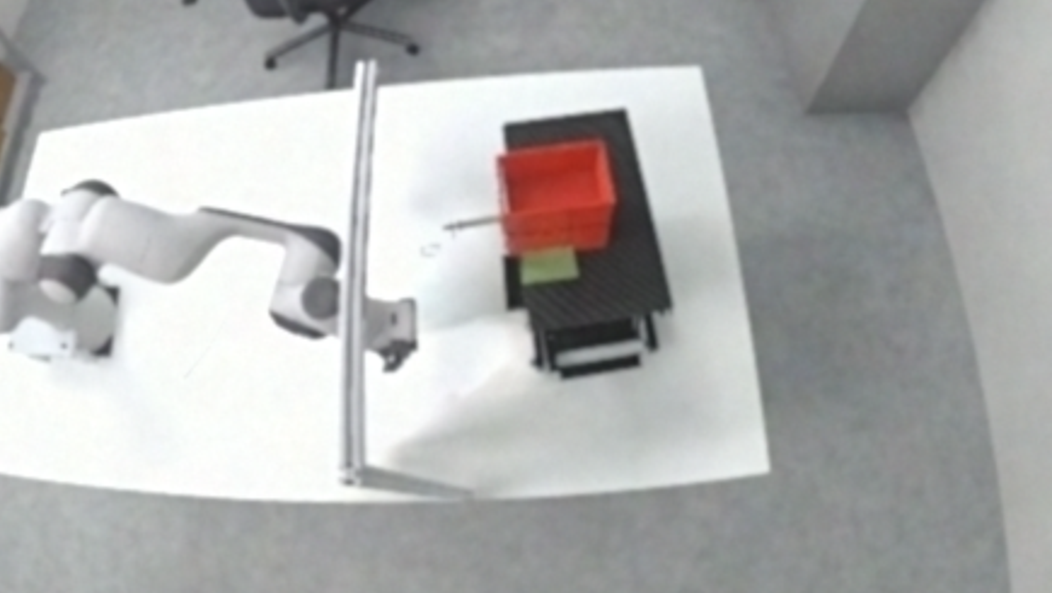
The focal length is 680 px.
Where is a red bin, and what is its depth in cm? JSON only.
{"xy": [555, 192], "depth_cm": 106.3}
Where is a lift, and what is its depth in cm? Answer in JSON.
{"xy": [605, 296], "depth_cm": 107.3}
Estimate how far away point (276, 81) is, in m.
2.497
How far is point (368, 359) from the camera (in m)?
1.313
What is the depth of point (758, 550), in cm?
180.5
